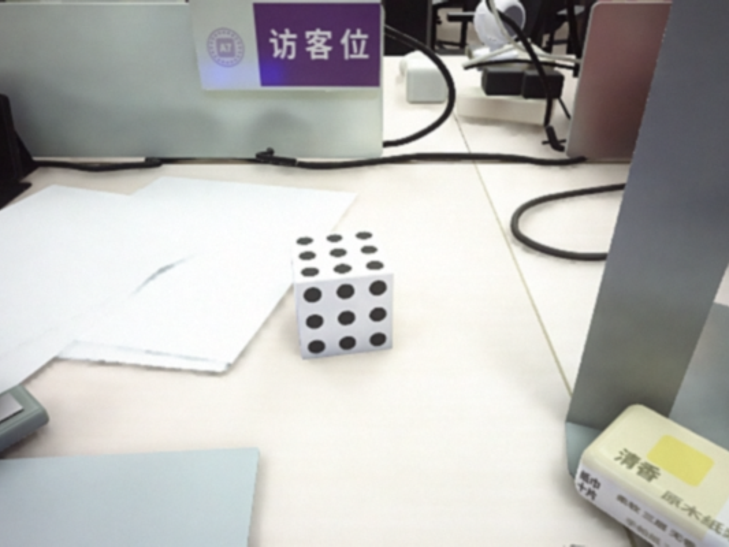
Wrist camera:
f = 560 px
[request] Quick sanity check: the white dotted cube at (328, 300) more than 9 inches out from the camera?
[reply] Yes.
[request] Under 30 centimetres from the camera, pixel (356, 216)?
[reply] No.
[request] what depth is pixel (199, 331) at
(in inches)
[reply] It's about 14.2 inches away.
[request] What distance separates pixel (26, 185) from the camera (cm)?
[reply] 57.1 centimetres.
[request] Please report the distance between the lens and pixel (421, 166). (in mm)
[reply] Around 616 millimetres.
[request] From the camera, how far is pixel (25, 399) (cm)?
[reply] It's about 29.2 centimetres away.
